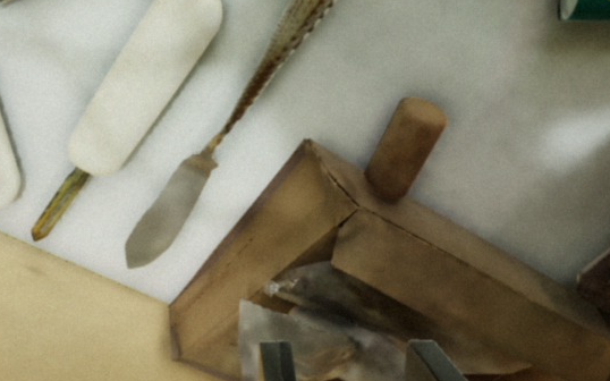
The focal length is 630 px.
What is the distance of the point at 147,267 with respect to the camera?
36.7cm

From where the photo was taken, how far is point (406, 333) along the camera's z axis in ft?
1.136

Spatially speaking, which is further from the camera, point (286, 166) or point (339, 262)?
point (286, 166)

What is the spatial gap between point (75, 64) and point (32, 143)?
0.179 feet

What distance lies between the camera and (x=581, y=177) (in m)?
0.331

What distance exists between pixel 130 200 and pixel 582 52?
23.1 centimetres

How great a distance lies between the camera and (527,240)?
1.172ft

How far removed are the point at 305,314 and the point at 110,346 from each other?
0.363 ft

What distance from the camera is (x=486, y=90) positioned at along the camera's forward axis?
0.981 ft

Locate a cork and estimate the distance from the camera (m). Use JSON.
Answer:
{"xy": [389, 178], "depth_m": 0.299}

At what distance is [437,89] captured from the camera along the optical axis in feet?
0.978

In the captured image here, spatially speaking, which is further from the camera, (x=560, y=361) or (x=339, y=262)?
(x=560, y=361)

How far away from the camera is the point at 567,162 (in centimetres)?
32.5

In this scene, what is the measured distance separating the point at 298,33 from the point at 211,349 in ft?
0.627

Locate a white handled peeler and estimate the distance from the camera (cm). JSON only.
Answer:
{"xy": [177, 49], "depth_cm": 26.3}

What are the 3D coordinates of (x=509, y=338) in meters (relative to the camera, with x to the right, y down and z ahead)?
(0.103, 0.075, 0.323)

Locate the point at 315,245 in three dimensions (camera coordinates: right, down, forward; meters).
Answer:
(0.005, 0.027, 0.305)

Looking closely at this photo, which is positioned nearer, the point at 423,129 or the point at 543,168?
the point at 423,129

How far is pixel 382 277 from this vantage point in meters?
0.297
